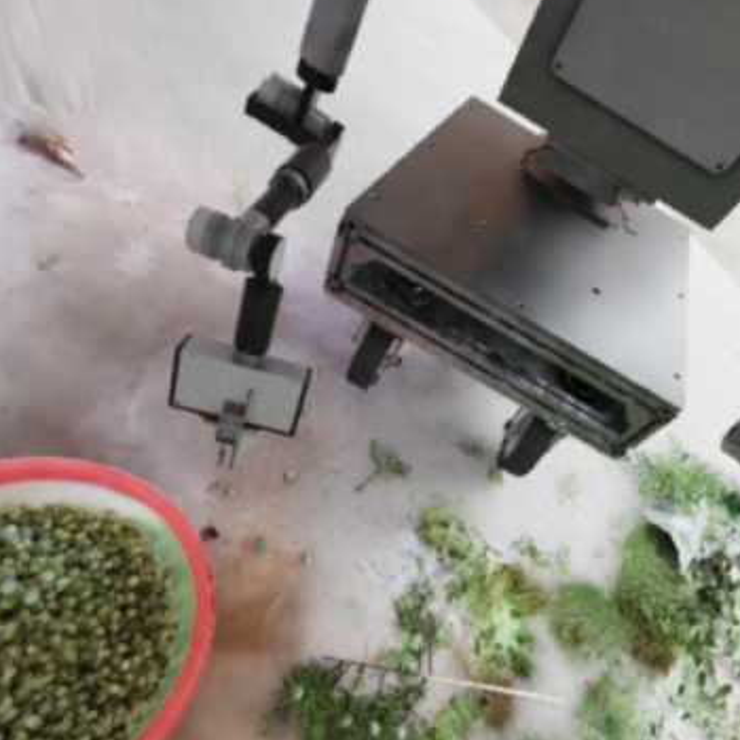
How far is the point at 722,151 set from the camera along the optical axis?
506 mm

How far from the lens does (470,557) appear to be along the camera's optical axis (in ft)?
2.580

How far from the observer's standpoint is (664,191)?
558 millimetres

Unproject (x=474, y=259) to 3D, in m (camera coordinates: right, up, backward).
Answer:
(0.144, 0.145, -0.662)

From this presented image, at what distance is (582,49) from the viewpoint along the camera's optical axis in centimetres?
51.8

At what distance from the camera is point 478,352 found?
71.3 cm

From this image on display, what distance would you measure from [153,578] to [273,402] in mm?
251

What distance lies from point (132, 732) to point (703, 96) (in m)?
0.872

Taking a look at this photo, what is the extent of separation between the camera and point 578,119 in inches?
22.04

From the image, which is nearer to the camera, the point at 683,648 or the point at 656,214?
the point at 683,648

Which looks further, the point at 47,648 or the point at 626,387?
the point at 626,387

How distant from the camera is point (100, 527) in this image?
661 millimetres

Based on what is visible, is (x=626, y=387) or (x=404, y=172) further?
(x=404, y=172)

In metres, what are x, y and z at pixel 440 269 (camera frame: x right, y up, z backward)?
(0.095, 0.124, -0.632)

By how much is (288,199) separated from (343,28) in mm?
260

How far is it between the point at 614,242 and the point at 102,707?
0.919m

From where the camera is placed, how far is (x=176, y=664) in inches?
22.21

